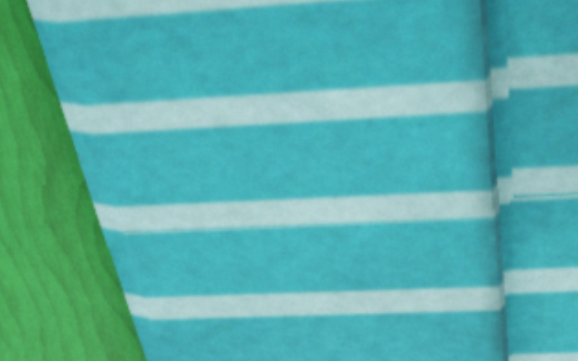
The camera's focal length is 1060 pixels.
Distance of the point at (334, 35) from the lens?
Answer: 7.8 in.
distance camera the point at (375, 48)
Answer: 7.9 in.
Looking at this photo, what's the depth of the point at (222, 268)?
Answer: 9.4 in.
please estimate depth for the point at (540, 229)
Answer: 8.9 in.
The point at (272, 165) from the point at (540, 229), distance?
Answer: 2.3 in.
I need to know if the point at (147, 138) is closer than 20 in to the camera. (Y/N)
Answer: Y.
